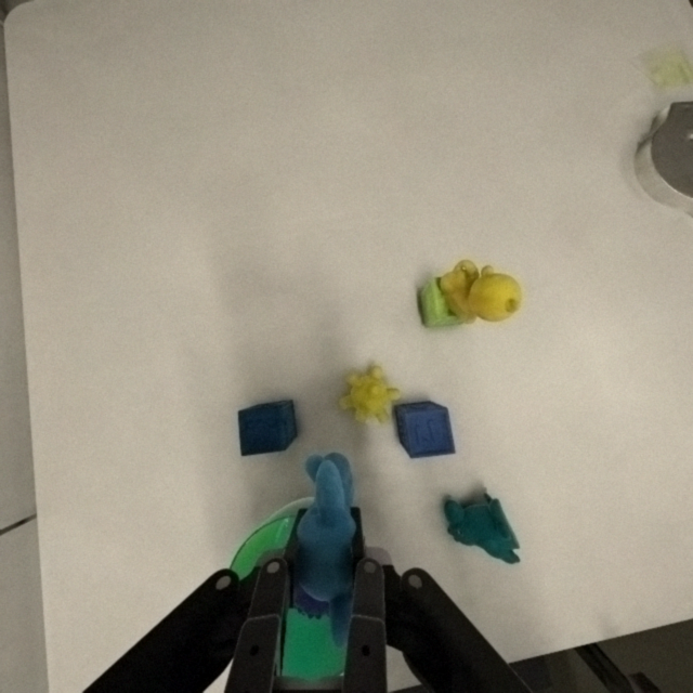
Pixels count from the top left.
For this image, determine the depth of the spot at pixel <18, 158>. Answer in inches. About 14.3 in.
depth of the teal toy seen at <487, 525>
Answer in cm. About 24.7 cm.
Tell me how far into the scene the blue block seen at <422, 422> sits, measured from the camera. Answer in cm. About 25.2 cm.
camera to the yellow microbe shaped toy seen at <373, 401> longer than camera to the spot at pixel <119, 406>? No.
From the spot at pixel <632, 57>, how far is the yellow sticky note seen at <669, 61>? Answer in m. About 0.059 m.
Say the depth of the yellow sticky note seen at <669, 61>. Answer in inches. About 13.9 in.
